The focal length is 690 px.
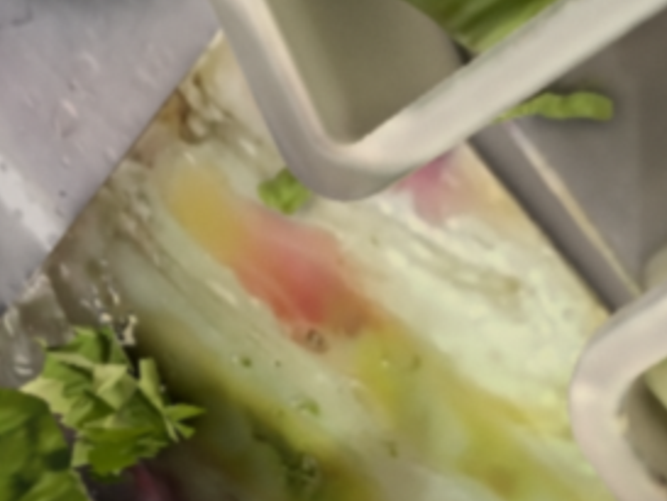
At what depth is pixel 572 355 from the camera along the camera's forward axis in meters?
0.26

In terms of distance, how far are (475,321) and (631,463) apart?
0.426 feet

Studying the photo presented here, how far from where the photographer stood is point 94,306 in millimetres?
368

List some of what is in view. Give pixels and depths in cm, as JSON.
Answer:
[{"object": "small green shred", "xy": [546, 108], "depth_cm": 24.7}]

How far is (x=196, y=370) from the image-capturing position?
0.35 metres

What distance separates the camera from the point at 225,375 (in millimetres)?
340

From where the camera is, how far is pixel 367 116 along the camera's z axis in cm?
18.7

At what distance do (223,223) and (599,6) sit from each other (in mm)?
215

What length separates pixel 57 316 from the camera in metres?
0.38

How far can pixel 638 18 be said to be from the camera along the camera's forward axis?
13.1 cm

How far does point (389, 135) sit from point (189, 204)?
185 millimetres

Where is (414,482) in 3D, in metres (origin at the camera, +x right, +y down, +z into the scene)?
(0.037, 0.108, 0.306)

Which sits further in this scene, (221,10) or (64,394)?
(64,394)

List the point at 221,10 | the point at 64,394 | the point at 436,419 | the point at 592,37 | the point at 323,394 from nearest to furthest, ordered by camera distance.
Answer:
the point at 592,37 → the point at 221,10 → the point at 436,419 → the point at 323,394 → the point at 64,394

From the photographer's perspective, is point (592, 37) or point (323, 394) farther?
point (323, 394)

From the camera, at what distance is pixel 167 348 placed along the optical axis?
0.35 m

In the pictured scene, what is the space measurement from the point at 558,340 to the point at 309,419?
0.13m

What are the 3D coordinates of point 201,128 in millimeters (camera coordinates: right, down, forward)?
(-55, -51, 314)
